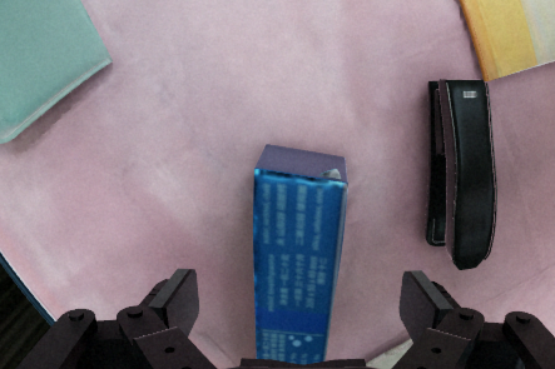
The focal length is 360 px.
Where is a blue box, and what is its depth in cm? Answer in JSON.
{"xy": [300, 209], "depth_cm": 20.2}
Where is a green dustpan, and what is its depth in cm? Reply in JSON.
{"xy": [8, 11], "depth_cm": 19.5}
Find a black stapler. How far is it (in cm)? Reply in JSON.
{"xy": [455, 106], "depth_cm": 19.4}
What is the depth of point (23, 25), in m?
0.201
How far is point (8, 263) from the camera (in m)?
0.276
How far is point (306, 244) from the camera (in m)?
0.209
